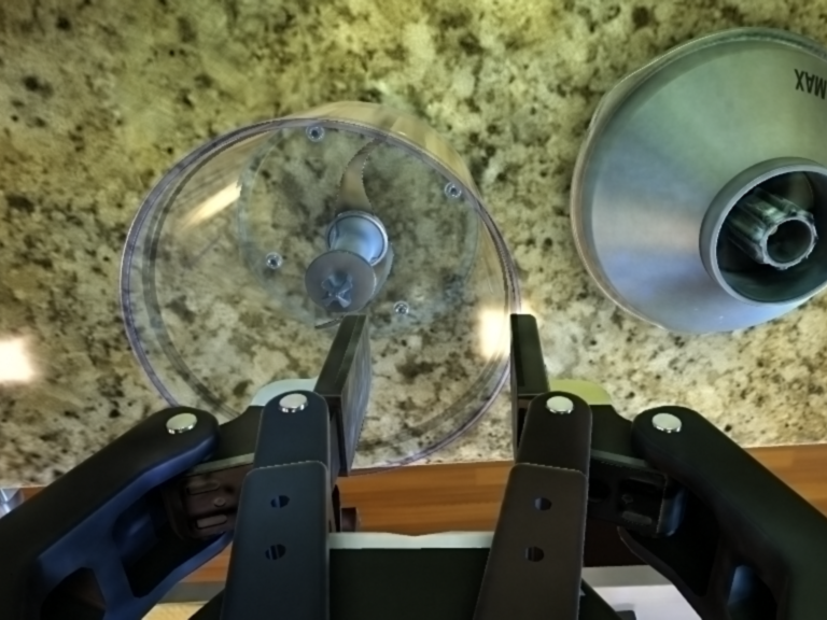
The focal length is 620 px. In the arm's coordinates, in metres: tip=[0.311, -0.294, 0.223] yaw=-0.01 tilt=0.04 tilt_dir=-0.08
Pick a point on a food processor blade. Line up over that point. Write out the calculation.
Food processor blade: pixel (352, 240)
Spot straight below the gripper: (443, 190)
Offset right in the picture ~ -0.039 m
Offset up in the picture ~ -0.009 m
Picture right, in the arm's axes = (cos(yaw), sin(yaw)) = (cos(-0.01), sin(-0.01)) = (1.000, -0.010)
Picture up, in the arm's axes = (-sin(yaw), cos(yaw)) = (0.010, 1.000)
Move = offset right * picture right + offset up * picture up = -0.039 * (1.000, -0.010) + (-0.009) * (0.010, 1.000) = (-0.039, -0.009) m
New position = tip + move = (0.311, -0.294) + (-0.039, -0.009) = (0.272, -0.303) m
Length of the move = sqrt((-0.039)**2 + (-0.009)**2) = 0.040 m
Lined up before moving (within 0.02 m)? 0.040 >= 0.02, so no
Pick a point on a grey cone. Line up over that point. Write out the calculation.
Grey cone: pixel (712, 224)
Spot straight below the gripper: (443, 190)
Offset right in the picture ~ 0.098 m
Offset up in the picture ~ 0.008 m, after correcting for the viewing angle (in raw pixels, the point is below the landing spot)
Picture right, in the arm's axes = (cos(yaw), sin(yaw)) = (cos(-0.01), sin(-0.01)) = (1.000, -0.010)
Picture up, in the arm's axes = (-sin(yaw), cos(yaw)) = (0.010, 1.000)
Move = offset right * picture right + offset up * picture up = 0.098 * (1.000, -0.010) + 0.008 * (0.010, 1.000) = (0.098, 0.007) m
New position = tip + move = (0.311, -0.294) + (0.098, 0.007) = (0.409, -0.287) m
Length of the move = sqrt(0.098**2 + 0.007**2) = 0.098 m
Lined up before moving (within 0.02 m)? 0.098 >= 0.02, so no
